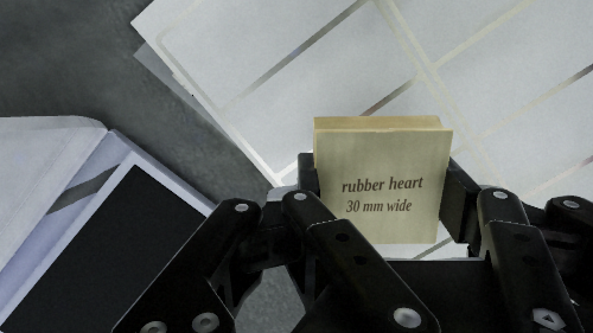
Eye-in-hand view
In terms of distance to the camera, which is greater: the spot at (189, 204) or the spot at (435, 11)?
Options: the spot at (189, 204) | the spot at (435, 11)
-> the spot at (189, 204)
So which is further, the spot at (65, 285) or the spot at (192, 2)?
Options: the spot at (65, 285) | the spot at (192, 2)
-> the spot at (65, 285)
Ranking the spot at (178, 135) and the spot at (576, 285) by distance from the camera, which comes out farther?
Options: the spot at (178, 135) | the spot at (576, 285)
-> the spot at (178, 135)
